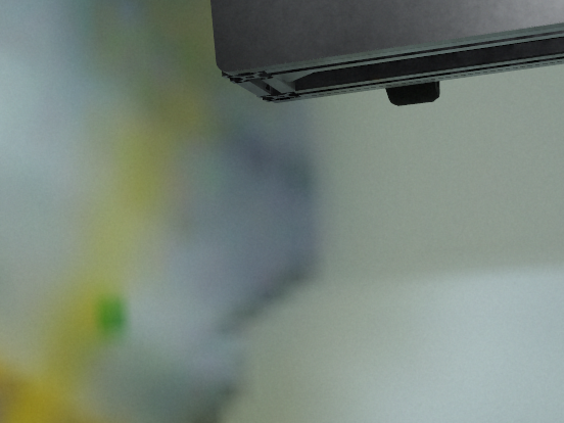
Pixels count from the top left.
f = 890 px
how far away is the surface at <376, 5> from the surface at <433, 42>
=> around 4.1 cm
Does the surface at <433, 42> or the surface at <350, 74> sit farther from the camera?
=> the surface at <350, 74>
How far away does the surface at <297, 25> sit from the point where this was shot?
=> around 55.0 cm
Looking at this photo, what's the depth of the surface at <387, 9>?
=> around 53.7 cm
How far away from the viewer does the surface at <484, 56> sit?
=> around 61.5 cm
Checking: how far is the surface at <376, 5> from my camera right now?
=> around 53.9 cm
